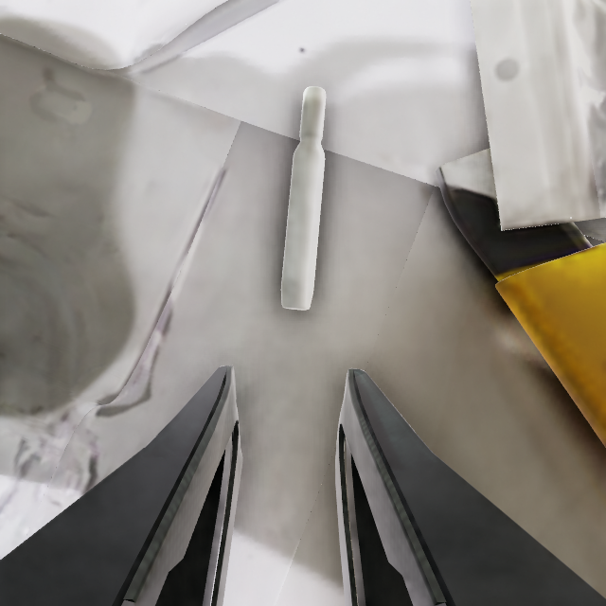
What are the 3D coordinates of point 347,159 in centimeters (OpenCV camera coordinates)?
(1.3, -4.1, 12.5)

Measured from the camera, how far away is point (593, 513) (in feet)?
0.40

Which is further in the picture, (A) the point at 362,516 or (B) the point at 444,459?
(B) the point at 444,459

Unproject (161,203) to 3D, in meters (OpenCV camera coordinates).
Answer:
(-0.039, -0.028, 0.121)

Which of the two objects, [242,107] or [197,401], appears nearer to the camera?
[197,401]

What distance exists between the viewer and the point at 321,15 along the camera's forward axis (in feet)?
0.42

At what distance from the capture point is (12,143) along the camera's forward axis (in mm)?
121

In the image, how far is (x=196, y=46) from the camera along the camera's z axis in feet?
0.41

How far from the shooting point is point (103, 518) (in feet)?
0.17

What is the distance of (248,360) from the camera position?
0.393 feet

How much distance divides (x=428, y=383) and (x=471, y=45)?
0.10 metres

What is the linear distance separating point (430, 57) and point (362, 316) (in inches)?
3.07

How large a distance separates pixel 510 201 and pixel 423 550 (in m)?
0.09

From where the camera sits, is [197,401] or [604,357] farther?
[604,357]

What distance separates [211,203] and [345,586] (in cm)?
9.6

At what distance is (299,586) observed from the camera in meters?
0.12

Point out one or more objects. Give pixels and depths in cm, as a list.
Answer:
- small grey tube [311,110]: 11.7 cm

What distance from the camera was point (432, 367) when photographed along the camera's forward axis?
0.12 meters
